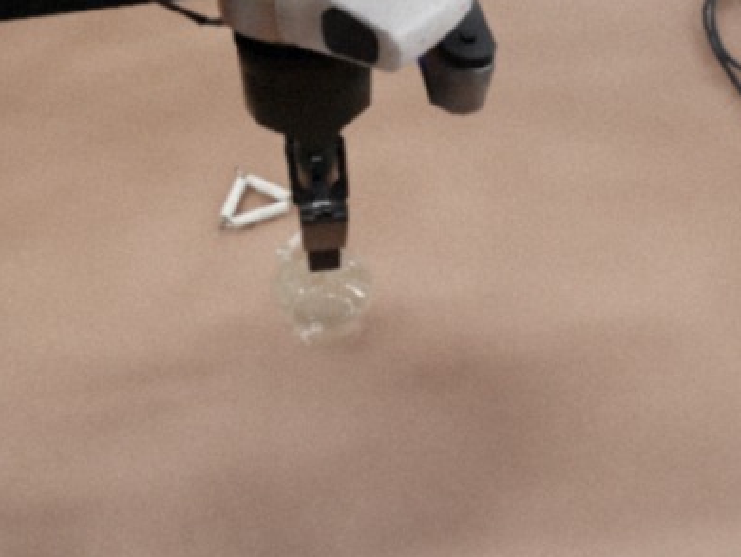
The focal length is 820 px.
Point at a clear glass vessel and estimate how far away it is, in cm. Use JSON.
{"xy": [339, 297], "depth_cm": 57.7}
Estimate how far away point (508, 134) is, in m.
0.810
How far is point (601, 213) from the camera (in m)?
0.722
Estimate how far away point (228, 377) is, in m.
0.645
